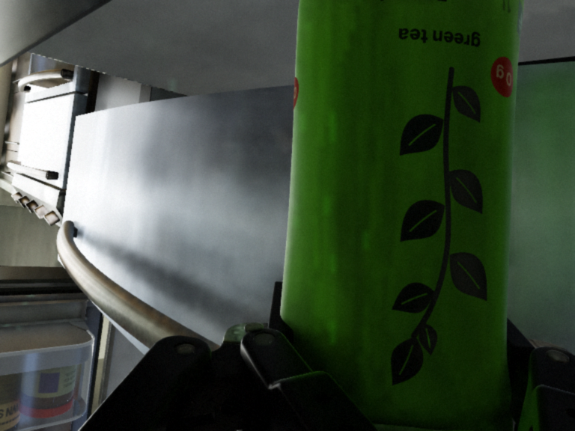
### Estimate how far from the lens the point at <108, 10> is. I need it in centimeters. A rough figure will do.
67 centimeters

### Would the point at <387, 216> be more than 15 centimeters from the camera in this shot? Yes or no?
no

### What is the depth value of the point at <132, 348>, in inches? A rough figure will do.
32 inches

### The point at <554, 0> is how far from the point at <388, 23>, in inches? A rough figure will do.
22 inches

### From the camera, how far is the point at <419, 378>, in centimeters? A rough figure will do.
11 centimeters

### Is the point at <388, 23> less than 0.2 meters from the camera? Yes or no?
yes

